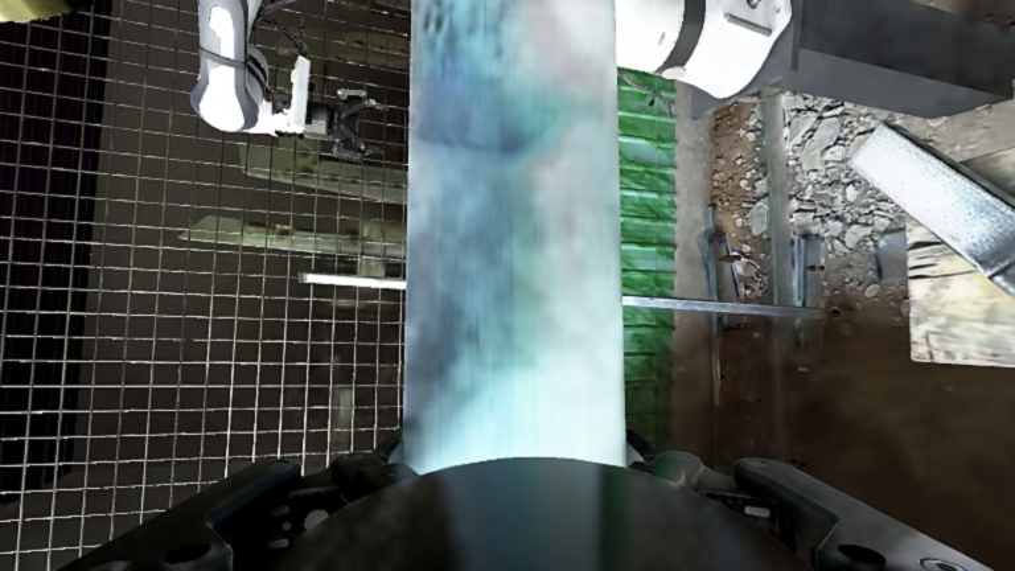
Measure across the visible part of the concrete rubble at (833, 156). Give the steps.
True size ≈ 18.3 cm
Edges: (826, 115), (838, 184)
Size in pixels = √((838 - 826)² + (184 - 115)²) = 70 px
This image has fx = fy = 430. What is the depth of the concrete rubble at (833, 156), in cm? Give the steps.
Distance = focal length × true size / size in pixels = 430 × 18.3 / 70 = 112.4 cm
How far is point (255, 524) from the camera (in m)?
0.103
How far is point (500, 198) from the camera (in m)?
0.149
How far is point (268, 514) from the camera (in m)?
0.104
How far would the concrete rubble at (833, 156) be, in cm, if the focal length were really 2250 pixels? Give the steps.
Distance = focal length × true size / size in pixels = 2250 × 18.3 / 70 = 588.2 cm
